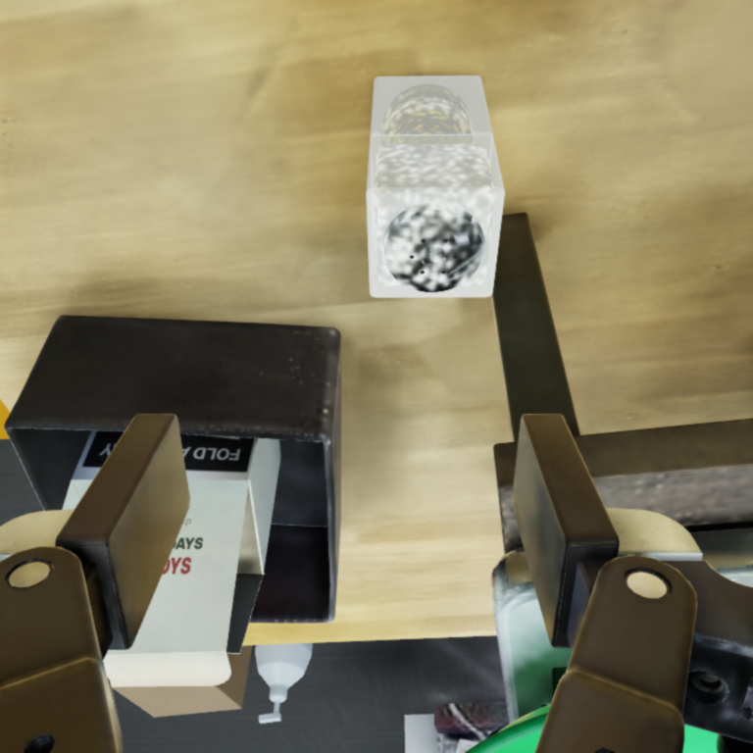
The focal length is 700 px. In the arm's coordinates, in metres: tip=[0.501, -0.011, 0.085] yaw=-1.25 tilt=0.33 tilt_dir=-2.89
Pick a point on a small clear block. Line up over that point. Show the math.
Small clear block: at (413, 149)
Where the gripper would land: (373, 105)
Error right in the image ≈ 0.013 m
Error up in the image ≈ 0.011 m, after correcting for the viewing angle (in raw pixels, the point is below the landing spot)
Image right, in the arm's axes = (cos(yaw), sin(yaw)) = (cos(-1.25), sin(-1.25)) = (0.315, -0.949)
Image up, in the arm's axes = (-sin(yaw), cos(yaw)) = (0.949, 0.315)
Move = error right × image right + error up × image up = 0.013 × (0.315, -0.949) + 0.011 × (0.949, 0.315) = (0.015, -0.009) m
Goal = tip + move = (0.501, -0.011) + (0.015, -0.009) = (0.516, -0.020) m
Length of the move = √(0.015² + (-0.009)²) = 0.017 m
Lined up to begin with (within 0.02 m)? 0.017 < 0.02, so yes
